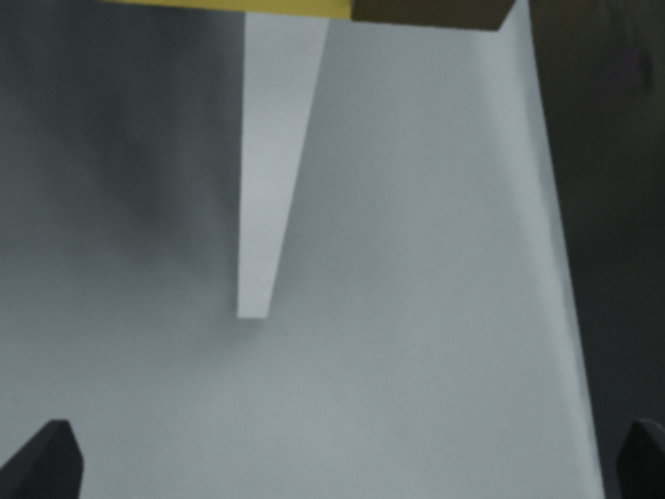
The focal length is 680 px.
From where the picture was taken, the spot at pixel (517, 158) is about 107.7 cm away.
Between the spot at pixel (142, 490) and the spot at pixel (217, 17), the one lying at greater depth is the spot at pixel (217, 17).
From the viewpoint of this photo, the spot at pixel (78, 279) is 92.3 cm away.
